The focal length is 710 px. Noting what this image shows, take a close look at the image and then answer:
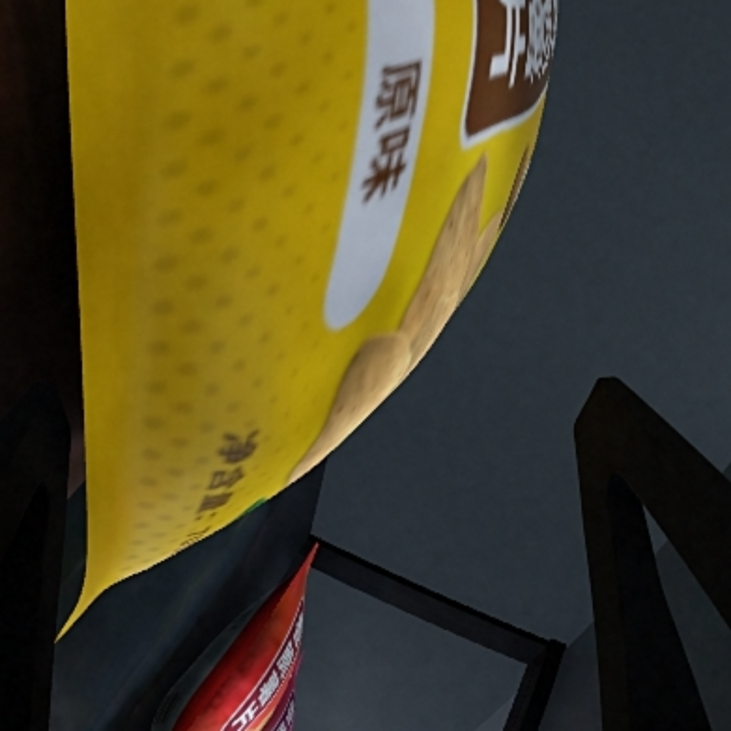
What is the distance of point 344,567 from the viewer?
2.511 feet

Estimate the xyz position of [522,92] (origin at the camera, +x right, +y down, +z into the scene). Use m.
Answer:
(0.036, -0.060, 0.147)

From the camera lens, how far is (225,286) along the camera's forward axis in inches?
4.00

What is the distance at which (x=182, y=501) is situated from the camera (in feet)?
0.428

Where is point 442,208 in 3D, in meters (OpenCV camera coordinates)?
(0.015, -0.029, 0.132)

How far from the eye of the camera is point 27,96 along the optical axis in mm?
107

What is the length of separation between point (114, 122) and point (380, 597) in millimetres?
762

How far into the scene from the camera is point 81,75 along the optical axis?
2.50 inches

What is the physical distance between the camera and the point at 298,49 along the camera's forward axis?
0.083 m

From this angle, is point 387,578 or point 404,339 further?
point 387,578

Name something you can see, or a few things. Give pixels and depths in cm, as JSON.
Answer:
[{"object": "red chip bag", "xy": [264, 634], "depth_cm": 47.2}]

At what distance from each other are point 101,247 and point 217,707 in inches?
16.62

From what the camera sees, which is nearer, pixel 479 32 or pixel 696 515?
pixel 696 515

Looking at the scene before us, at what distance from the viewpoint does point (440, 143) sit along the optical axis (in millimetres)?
118

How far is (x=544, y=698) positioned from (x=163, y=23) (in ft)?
2.396

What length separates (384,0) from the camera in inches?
3.51

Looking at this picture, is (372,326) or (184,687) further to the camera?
(184,687)

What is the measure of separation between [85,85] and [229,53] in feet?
0.065
